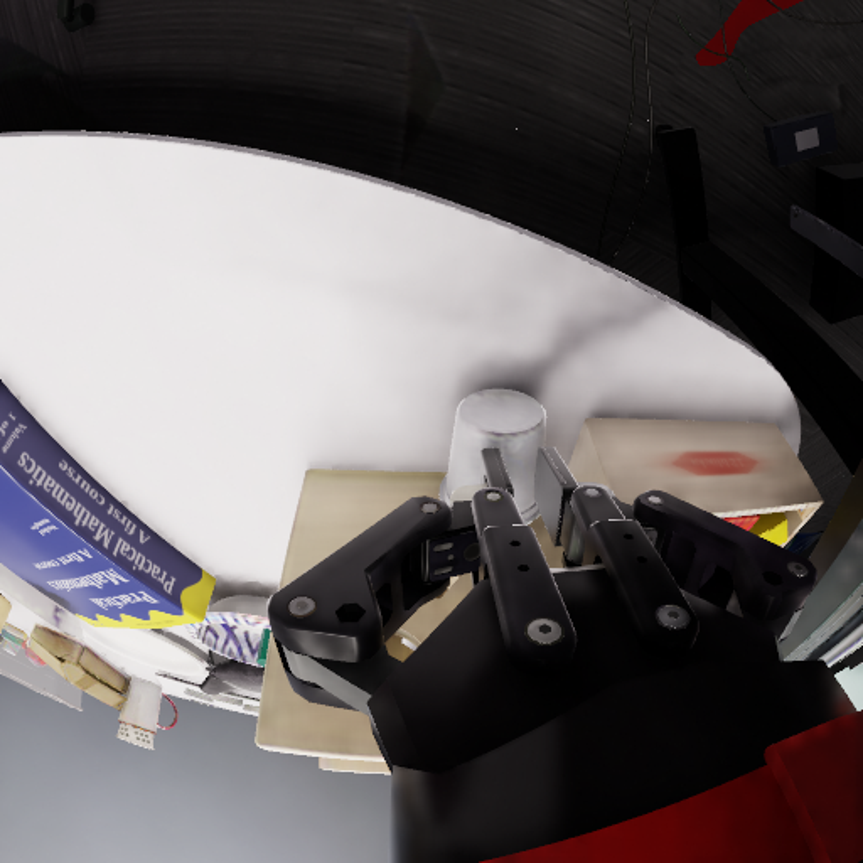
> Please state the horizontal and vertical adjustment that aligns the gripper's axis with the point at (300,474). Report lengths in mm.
Left 104 millimetres; down 31 millimetres.
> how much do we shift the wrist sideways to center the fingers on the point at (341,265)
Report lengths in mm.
Left 66 millimetres.
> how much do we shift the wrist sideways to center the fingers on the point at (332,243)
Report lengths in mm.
Left 68 millimetres.
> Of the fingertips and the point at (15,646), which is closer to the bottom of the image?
The point at (15,646).
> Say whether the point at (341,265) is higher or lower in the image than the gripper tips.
Higher.
